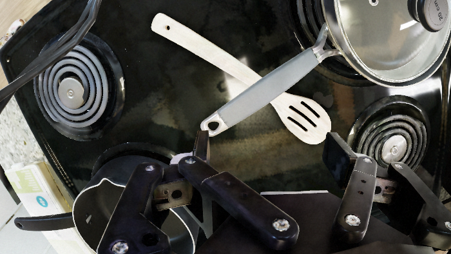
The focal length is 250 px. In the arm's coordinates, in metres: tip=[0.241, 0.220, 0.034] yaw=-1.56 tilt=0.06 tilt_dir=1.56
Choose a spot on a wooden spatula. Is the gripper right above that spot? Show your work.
Wooden spatula: at (184, 33)
Where the gripper would land: (257, 103)
Error right in the picture ≈ -0.089 m
Error up in the picture ≈ 0.068 m
Picture right, in the arm's axes = (cos(yaw), sin(yaw)) = (cos(-1.56), sin(-1.56)) = (0.011, -1.000)
Picture up, in the arm's axes = (-sin(yaw), cos(yaw)) = (1.000, 0.011)
Move = error right × picture right + error up × picture up = -0.089 × (0.011, -1.000) + 0.068 × (1.000, 0.011) = (0.067, 0.090) m
Goal = tip + move = (0.241, 0.220) + (0.067, 0.090) = (0.308, 0.310) m
Distance to move = √(0.067² + 0.090²) = 0.112 m
Lined up (within 0.02 m)? 0.112 ≥ 0.02, so no
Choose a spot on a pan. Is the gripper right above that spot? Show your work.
Pan: at (290, 69)
Where the gripper would land: (257, 103)
Error right in the picture ≈ 0.033 m
Error up in the picture ≈ 0.034 m
Picture right, in the arm's axes = (cos(yaw), sin(yaw)) = (cos(-1.56), sin(-1.56)) = (0.011, -1.000)
Picture up, in the arm's axes = (-sin(yaw), cos(yaw)) = (1.000, 0.011)
Move = error right × picture right + error up × picture up = 0.033 × (0.011, -1.000) + 0.034 × (1.000, 0.011) = (0.034, -0.033) m
Goal = tip + move = (0.241, 0.220) + (0.034, -0.033) = (0.275, 0.187) m
Distance to move = √(0.034² + (-0.033)²) = 0.047 m
Lined up (within 0.02 m)? 0.047 ≥ 0.02, so no
